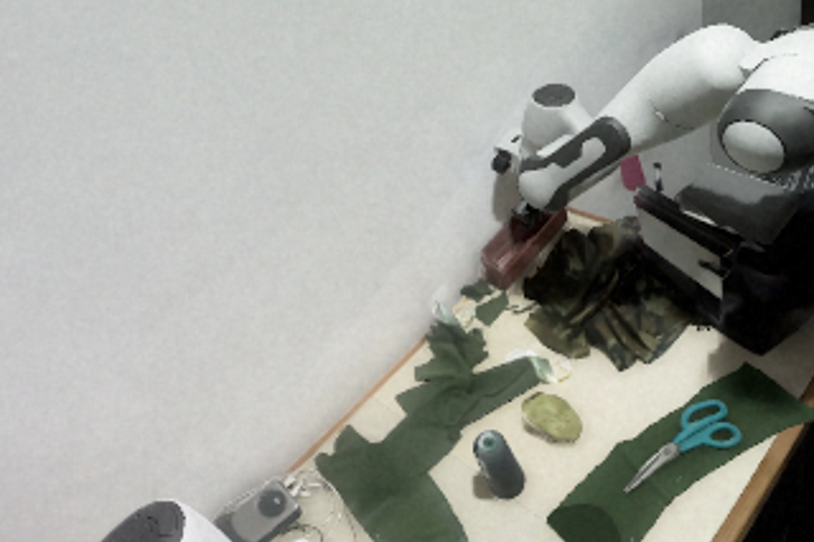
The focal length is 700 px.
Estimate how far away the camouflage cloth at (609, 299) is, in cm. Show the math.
Physical size: about 24.4 cm
Endpoints: (542, 346), (651, 271)
Size in pixels = sqrt((651 - 542)^2 + (346 - 271)^2) = 132 px
Depth = focal length * physical size / size in pixels = 700 * 24.4 / 132 = 129.4 cm
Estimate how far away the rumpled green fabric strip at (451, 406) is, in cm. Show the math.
Physical size: about 27.3 cm
Endpoints: (392, 447), (521, 359)
Size in pixels = sqrt((521 - 392)^2 + (447 - 359)^2) = 156 px
Depth = focal length * physical size / size in pixels = 700 * 27.3 / 156 = 122.5 cm
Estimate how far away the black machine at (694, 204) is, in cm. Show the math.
Physical size: about 25.4 cm
Endpoints: (635, 186), (780, 231)
Size in pixels = sqrt((780 - 635)^2 + (231 - 186)^2) = 152 px
Depth = focal length * physical size / size in pixels = 700 * 25.4 / 152 = 117.0 cm
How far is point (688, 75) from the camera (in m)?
0.837
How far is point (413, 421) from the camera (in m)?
1.219
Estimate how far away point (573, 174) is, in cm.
102.9
